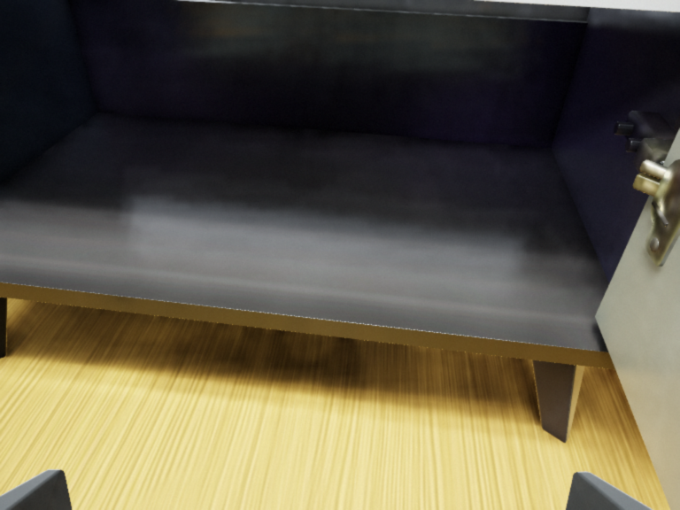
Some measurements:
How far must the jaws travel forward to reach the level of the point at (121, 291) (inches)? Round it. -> 10
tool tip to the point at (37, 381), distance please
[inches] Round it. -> 17
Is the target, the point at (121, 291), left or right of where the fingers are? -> left
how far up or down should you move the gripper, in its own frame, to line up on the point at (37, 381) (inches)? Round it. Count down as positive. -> 7
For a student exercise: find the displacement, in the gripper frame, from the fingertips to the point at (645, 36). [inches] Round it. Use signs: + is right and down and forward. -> [9, -4, 12]
